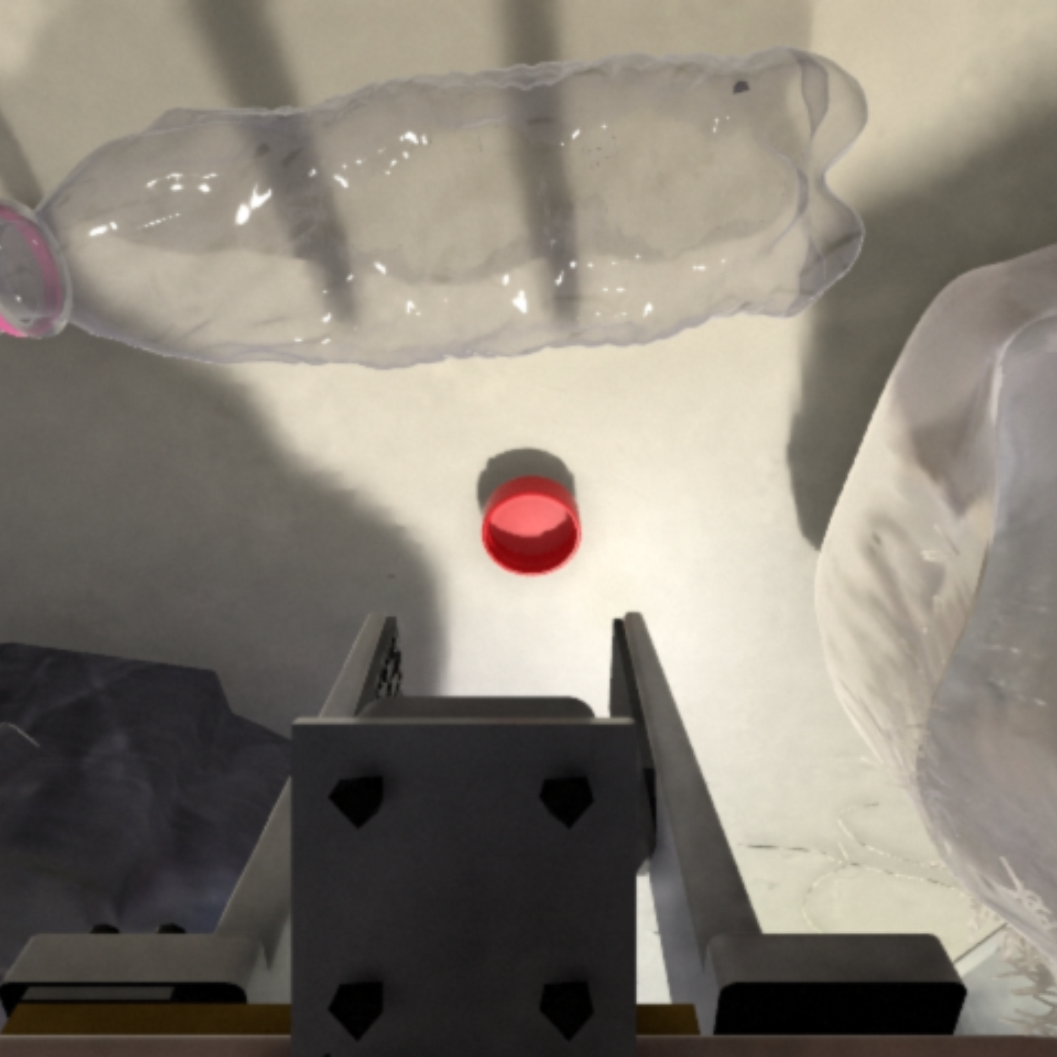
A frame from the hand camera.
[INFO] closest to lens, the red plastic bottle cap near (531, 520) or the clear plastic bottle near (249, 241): the clear plastic bottle
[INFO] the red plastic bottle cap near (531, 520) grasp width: 30 mm
